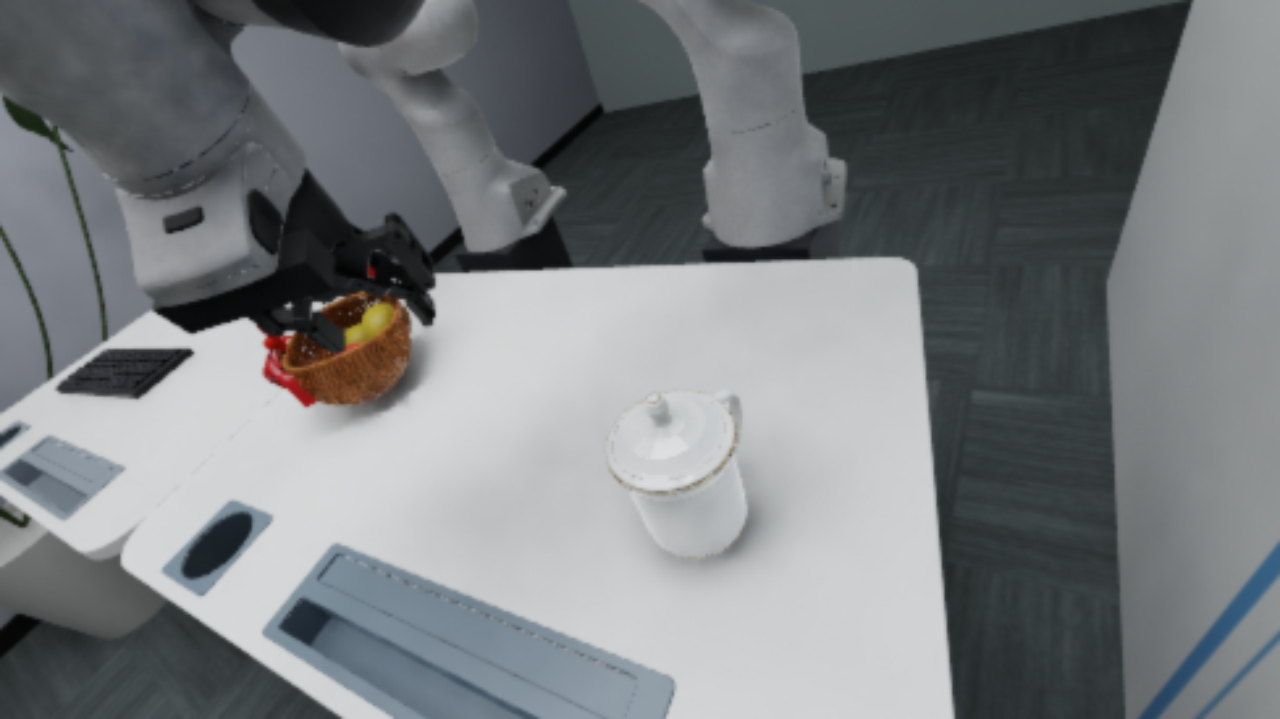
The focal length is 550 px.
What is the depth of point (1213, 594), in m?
0.615
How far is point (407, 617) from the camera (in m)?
0.463
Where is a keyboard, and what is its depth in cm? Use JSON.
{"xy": [142, 366], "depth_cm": 107.4}
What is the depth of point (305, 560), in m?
0.554
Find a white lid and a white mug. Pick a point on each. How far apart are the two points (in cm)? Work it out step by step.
White lid: at (688, 429), depth ~ 35.6 cm
White mug: at (675, 518), depth ~ 37.2 cm
Difference across the image ~ 6.2 cm
Depth difference = 37.2 - 35.6 = 1.6 cm
Straight-line distance = sqrt(difference across the image**2 + depth difference**2) = sqrt(6.2**2 + 1.6**2) = 6.4 cm
